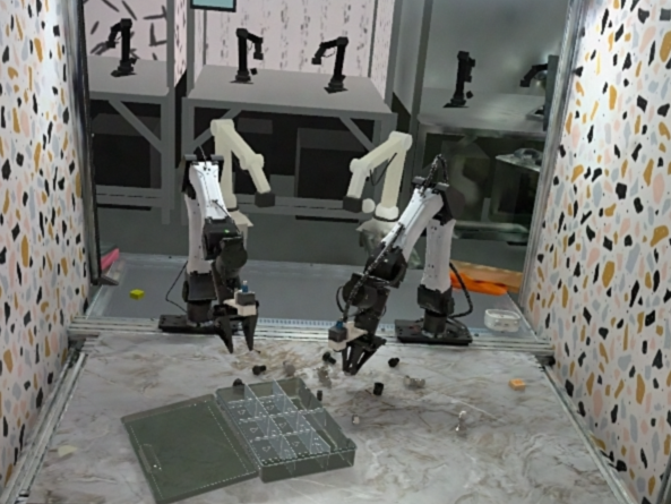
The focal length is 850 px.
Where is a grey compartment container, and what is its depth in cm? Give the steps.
Position in the image: (256, 429)
Edge pixels: (136, 458), (333, 417)
Size in pixels = √((333 − 136)² + (458 − 417)²) = 201 px
True size ≈ 40.2 cm
Distance from the camera = focal length × true size ÷ size in pixels = 850 × 40.2 ÷ 201 = 170.0 cm
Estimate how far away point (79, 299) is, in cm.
222.8
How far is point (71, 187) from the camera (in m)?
2.138
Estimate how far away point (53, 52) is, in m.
1.967
